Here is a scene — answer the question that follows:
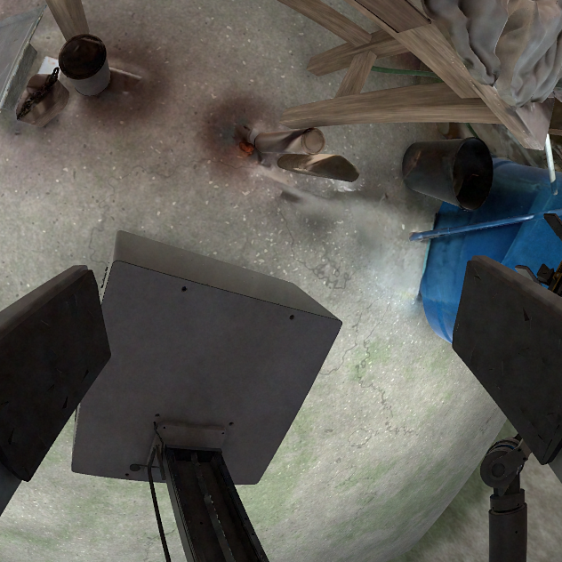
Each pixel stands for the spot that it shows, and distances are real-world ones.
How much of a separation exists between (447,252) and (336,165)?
2.409 feet

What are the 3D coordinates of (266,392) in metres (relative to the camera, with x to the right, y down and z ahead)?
(-0.034, 0.270, 0.823)

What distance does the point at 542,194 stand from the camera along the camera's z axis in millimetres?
971

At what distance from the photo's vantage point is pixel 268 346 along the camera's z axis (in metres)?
0.777

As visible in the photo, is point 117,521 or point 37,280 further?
point 117,521

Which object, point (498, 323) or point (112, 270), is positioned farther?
point (112, 270)

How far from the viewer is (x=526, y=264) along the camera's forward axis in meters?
0.948

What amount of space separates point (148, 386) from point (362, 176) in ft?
2.930

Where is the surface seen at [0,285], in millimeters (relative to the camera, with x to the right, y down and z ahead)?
(-768, 15, 753)

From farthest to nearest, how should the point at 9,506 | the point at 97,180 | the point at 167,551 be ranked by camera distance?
the point at 9,506
the point at 97,180
the point at 167,551

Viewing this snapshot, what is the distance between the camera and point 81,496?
1083 millimetres

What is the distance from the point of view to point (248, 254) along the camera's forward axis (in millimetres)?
1037

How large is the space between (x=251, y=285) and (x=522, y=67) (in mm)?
679

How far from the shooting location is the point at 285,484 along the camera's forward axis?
151.7 centimetres

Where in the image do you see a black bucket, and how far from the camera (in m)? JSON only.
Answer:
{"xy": [461, 168], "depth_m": 1.122}

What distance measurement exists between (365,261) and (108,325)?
2.946 ft

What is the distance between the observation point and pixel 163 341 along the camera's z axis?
26.33 inches

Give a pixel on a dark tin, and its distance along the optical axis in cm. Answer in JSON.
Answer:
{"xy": [74, 56], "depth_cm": 50.2}

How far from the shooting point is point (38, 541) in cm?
107.2
